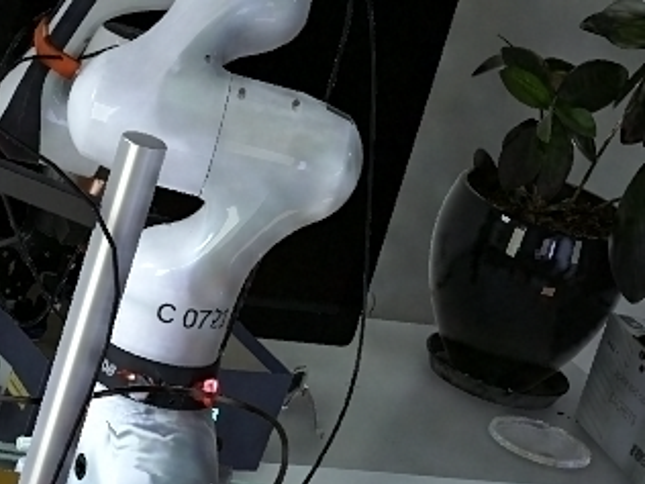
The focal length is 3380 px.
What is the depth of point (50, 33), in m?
3.272
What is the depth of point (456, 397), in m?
3.962
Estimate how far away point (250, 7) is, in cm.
288.0
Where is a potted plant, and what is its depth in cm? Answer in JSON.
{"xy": [492, 284], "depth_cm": 390.8}
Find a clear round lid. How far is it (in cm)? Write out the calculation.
Location: (562, 450)
Endpoints: (490, 425), (589, 458)
Size in the image = √((589 - 490)² + (458 - 425)²) = 104 px
True size ≈ 11.9 cm
Depth = focal length · true size / size in the image = 3380 · 11.9 / 104 = 386.8 cm
